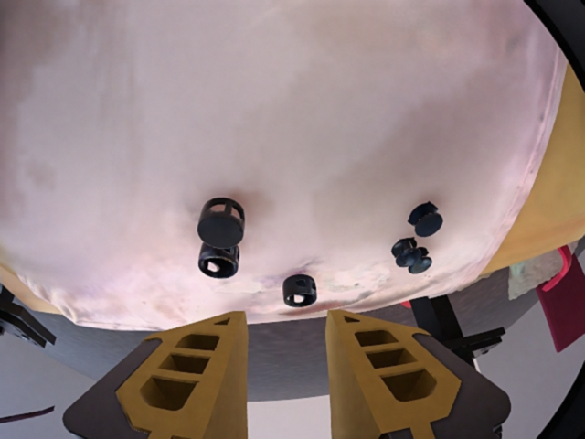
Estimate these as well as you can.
The range from the camera to the dark plastic component at 428,226 is 9.5 centimeters.
The black housing at 223,234 is more remote from the camera than pixel 125,102 by 2.5 centimeters.
Measured from the camera, pixel 526,98 is 6.3 centimeters away.
Pixel 61,38 has a depth from the camera of 4.2 centimeters.
